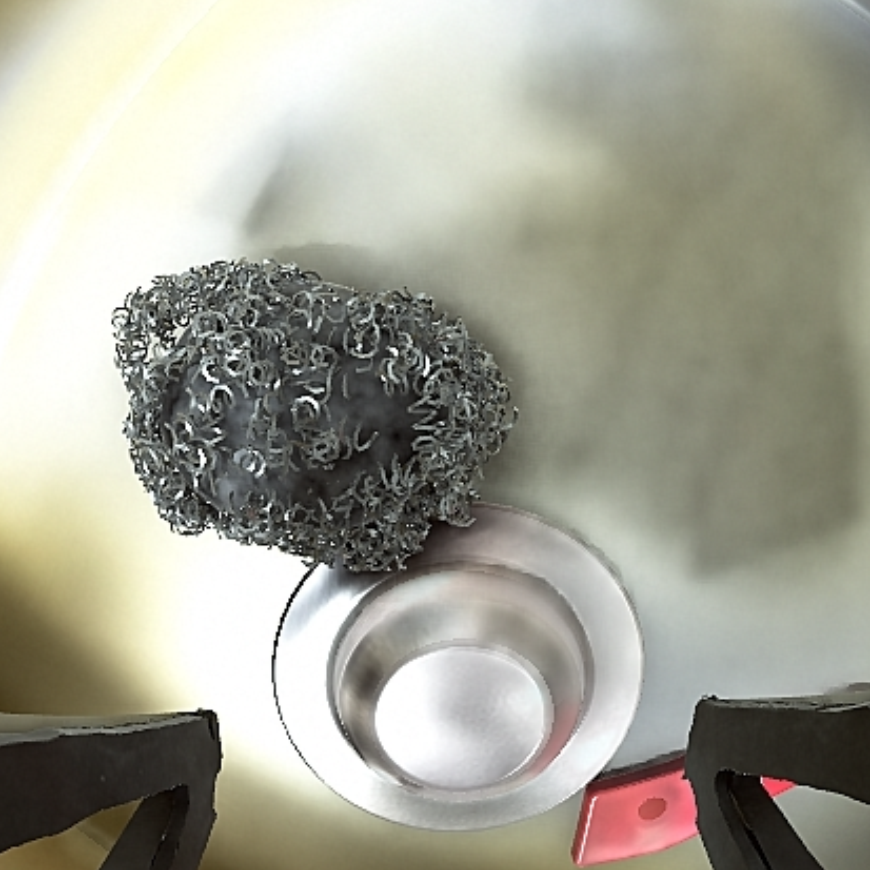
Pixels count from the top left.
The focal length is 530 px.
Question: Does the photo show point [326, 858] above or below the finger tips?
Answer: Below.

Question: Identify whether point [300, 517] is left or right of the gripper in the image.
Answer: Left.

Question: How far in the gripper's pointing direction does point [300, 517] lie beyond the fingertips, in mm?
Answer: 20 millimeters.

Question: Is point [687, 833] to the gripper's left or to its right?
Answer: Right.

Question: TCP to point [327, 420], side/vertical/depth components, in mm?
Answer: Left: 20 millimeters, up: 52 millimeters and forward: 14 millimeters.

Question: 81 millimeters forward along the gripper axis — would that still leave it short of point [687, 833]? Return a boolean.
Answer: False

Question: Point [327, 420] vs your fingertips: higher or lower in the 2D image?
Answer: Higher.

